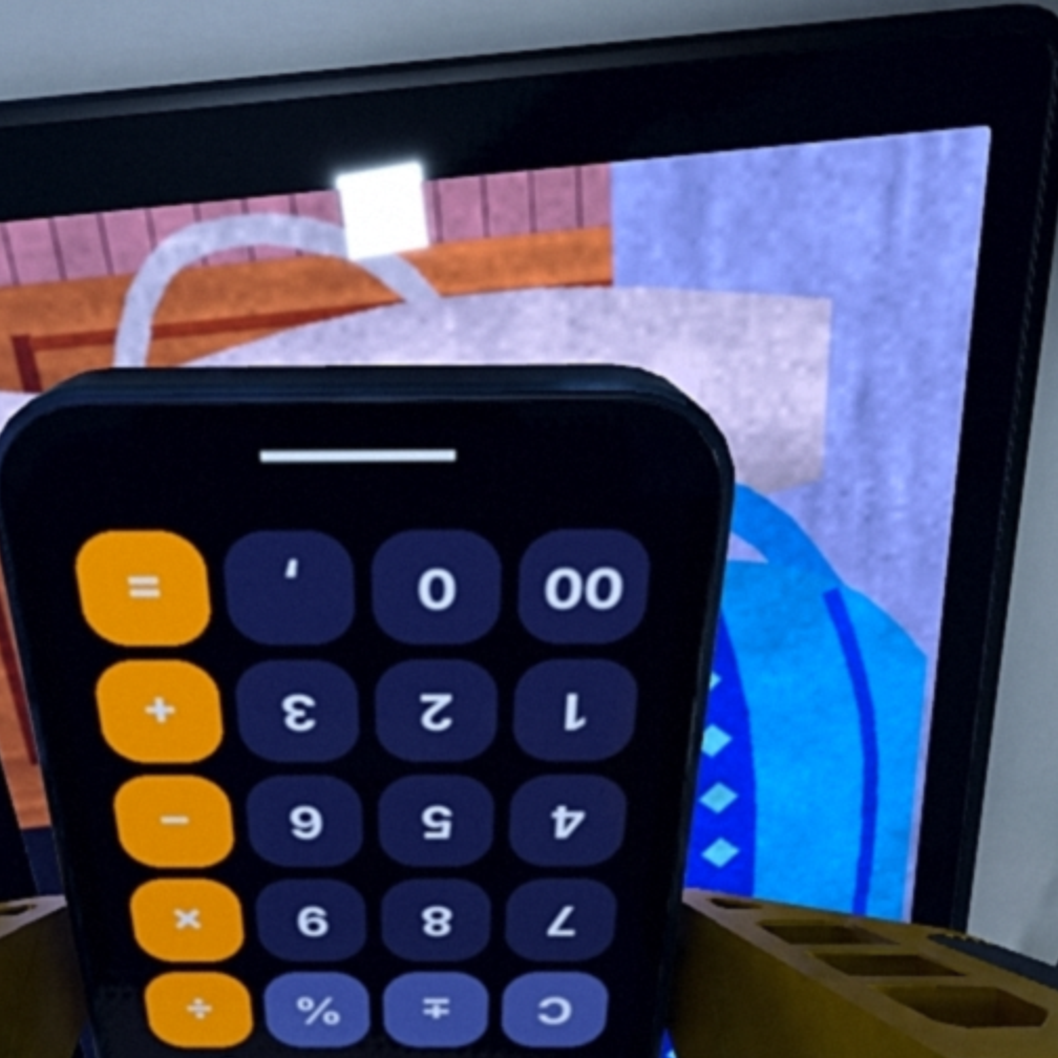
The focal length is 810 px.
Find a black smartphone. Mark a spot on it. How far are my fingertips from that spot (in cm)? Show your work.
Where the fingertips would meet: at (378, 943), depth ≈ 11.2 cm
Black smartphone: at (355, 949), depth ≈ 10.1 cm
Forward = object depth - fingertip depth = 10.1 - 11.2 = -1.1 cm
Right of the fingertips ≈ -0.2 cm
Down from the fingertips ≈ -0.6 cm
Total distance = sqrt(forward^2 + right^2 + down^2) = sqrt((-1.1)^2 + (-0.2)^2 + (-0.6)^2) = 1.3 cm
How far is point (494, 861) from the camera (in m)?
0.096
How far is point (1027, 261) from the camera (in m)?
0.111
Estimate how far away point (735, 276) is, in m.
0.110
